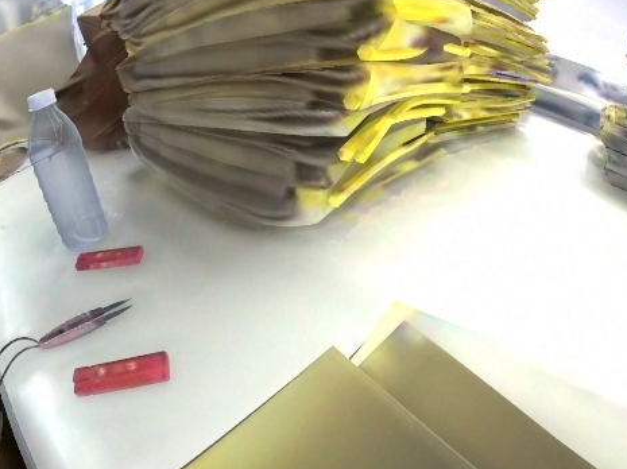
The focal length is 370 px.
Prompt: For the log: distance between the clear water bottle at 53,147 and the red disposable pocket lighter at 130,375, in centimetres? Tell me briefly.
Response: Approximately 23.9 centimeters.

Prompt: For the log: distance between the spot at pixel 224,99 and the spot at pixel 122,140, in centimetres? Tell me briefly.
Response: Approximately 40.4 centimeters.

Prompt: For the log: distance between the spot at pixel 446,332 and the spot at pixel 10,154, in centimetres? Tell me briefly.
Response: Approximately 93.3 centimeters.

